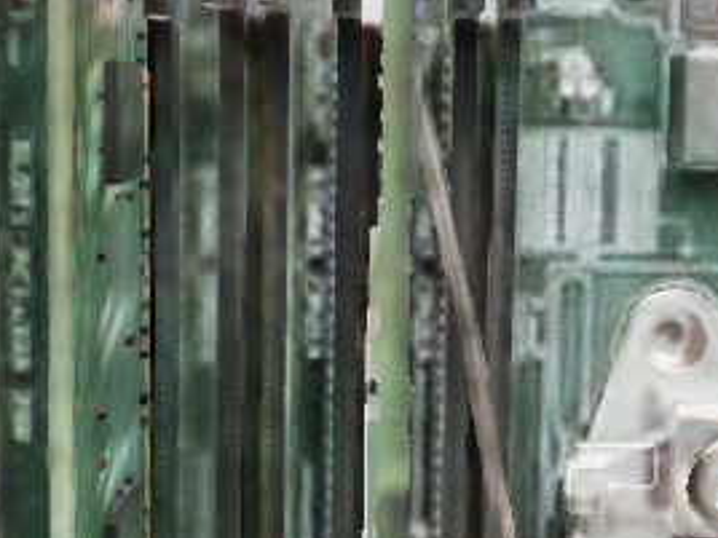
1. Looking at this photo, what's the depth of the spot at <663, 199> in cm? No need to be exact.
13 cm
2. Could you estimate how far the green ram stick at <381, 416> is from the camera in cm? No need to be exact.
8 cm
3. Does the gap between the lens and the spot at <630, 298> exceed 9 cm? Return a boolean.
true
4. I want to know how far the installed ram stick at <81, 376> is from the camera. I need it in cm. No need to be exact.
10 cm
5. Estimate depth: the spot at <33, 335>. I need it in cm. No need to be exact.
13 cm
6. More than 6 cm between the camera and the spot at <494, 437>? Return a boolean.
true
